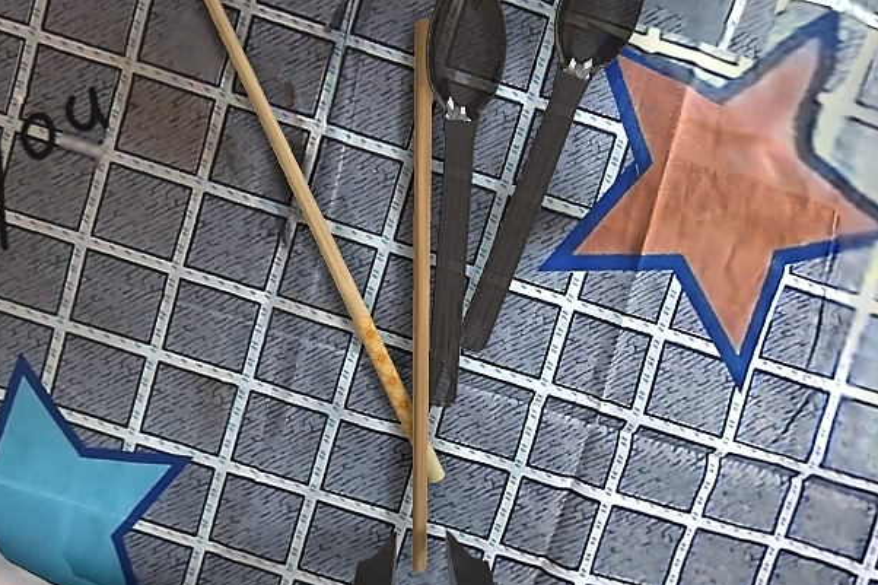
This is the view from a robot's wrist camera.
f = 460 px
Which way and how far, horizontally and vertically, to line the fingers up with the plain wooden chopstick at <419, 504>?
left 0.1 centimeters, up 1.2 centimeters
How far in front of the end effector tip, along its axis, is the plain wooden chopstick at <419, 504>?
0.5 centimeters
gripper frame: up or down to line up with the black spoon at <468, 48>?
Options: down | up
up
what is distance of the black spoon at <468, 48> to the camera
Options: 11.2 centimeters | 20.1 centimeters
20.1 centimeters
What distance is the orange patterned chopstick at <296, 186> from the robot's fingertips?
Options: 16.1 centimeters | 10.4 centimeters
16.1 centimeters
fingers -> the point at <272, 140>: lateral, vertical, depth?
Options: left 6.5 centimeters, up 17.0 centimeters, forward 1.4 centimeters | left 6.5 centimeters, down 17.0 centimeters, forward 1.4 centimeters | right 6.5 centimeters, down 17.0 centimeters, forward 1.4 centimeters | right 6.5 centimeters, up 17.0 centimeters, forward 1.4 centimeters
left 6.5 centimeters, up 17.0 centimeters, forward 1.4 centimeters
